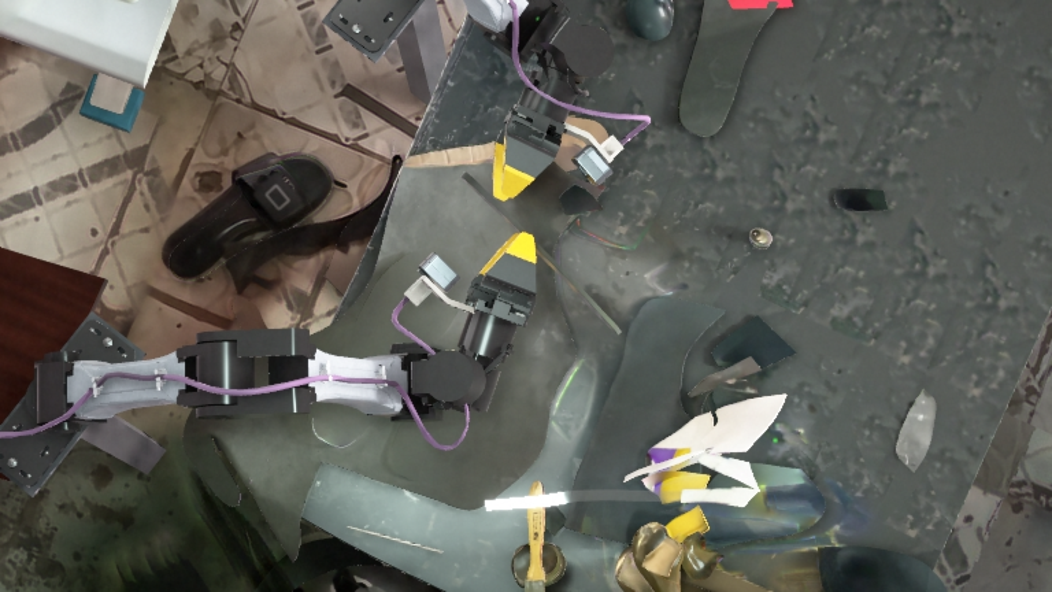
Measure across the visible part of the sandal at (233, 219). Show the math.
Real size ≈ 24.8 cm
Edges: (170, 255), (325, 168)
Apparent size = sqrt((325 - 170)^2 + (255 - 168)^2) = 178 px
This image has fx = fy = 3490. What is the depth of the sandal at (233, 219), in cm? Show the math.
Distance from the camera = focal length * real size / apparent size = 3490 * 24.8 / 178 = 486.2 cm
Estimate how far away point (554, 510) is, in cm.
402.3
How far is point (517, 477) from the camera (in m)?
4.03
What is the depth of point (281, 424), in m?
4.04
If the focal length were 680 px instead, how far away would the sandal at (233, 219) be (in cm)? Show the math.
Distance from the camera = focal length * real size / apparent size = 680 * 24.8 / 178 = 94.7 cm
